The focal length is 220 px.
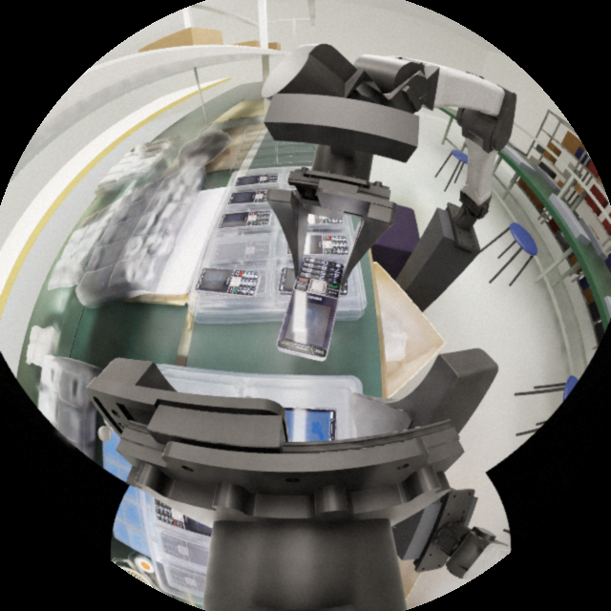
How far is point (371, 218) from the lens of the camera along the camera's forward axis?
0.147 metres

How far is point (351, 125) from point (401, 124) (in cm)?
3.0

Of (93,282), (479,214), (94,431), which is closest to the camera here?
(94,431)

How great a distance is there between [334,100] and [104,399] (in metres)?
0.170

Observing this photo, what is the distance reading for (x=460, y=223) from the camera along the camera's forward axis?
49.8cm

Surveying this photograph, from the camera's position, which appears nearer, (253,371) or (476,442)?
(253,371)

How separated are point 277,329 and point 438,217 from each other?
0.582 metres

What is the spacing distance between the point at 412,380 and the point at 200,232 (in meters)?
1.181

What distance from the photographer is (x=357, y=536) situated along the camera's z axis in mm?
30

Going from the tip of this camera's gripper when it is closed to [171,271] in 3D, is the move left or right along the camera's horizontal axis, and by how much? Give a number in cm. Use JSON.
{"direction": "left", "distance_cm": 29.9}

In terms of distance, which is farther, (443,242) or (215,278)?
(443,242)

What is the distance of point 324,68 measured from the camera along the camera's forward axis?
9.9 centimetres

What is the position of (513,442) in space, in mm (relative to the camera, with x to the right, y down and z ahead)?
(1411, 931, 811)

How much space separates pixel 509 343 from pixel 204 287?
1.881m

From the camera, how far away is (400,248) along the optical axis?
0.976 m

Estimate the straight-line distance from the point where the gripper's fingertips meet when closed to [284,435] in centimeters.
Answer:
11.8

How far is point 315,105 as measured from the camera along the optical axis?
0.302 ft

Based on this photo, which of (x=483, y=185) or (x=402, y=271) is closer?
(x=483, y=185)

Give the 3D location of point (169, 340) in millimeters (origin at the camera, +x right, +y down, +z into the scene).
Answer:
(-273, 70, 384)

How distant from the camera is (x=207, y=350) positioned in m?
0.374

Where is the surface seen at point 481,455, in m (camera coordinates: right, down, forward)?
(1.073, 0.916, 0.817)

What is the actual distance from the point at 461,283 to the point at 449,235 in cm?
111.4

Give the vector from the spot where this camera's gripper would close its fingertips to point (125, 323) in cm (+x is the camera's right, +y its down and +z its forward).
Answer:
(-41.7, -3.0, 24.2)

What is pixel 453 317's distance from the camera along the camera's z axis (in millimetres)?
1227

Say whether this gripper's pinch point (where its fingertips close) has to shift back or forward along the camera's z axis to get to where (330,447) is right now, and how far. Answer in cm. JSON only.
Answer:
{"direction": "back", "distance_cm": 11.6}

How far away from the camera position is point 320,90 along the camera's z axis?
11.2 centimetres

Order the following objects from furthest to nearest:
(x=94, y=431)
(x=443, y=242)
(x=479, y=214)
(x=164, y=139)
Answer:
(x=164, y=139) > (x=443, y=242) > (x=479, y=214) > (x=94, y=431)
